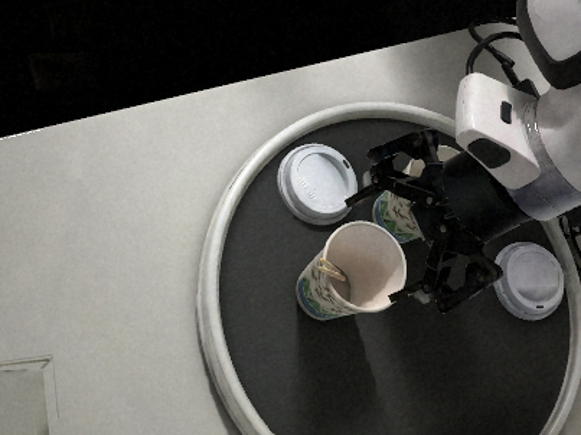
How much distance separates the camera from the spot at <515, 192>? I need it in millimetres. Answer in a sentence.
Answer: The range from the camera to the spot at <515, 192> is 805 mm.
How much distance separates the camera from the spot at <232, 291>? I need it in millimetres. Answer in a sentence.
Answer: The range from the camera to the spot at <232, 291> is 1096 mm.
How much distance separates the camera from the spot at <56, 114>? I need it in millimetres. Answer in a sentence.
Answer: The range from the camera to the spot at <56, 114> is 2019 mm.
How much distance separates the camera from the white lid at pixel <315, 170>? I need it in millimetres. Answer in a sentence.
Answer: The range from the camera to the white lid at pixel <315, 170> is 1151 mm.
